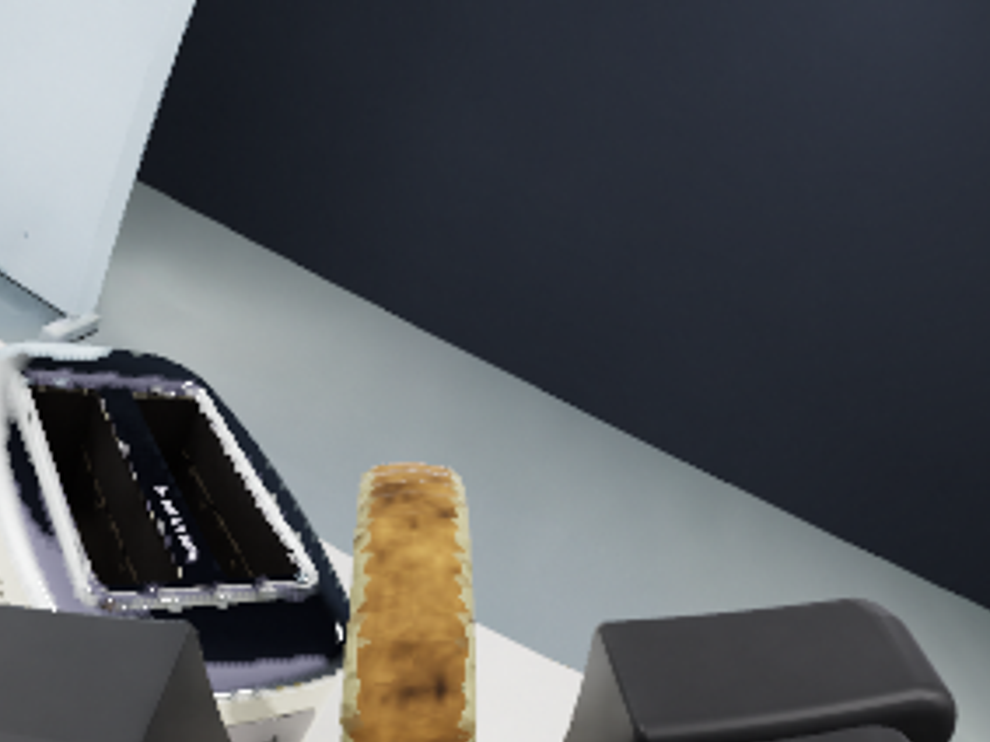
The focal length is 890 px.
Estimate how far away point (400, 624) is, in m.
0.130
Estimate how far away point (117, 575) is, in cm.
40.9
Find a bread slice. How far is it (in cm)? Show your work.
Pixel: (407, 638)
Edges: (349, 614), (472, 614)
Size in the image = 472 - 349 = 123 px
True size ≈ 1.9 cm
Depth = focal length * true size / size in the image = 890 * 1.9 / 123 = 13.7 cm
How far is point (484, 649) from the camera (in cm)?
65.2
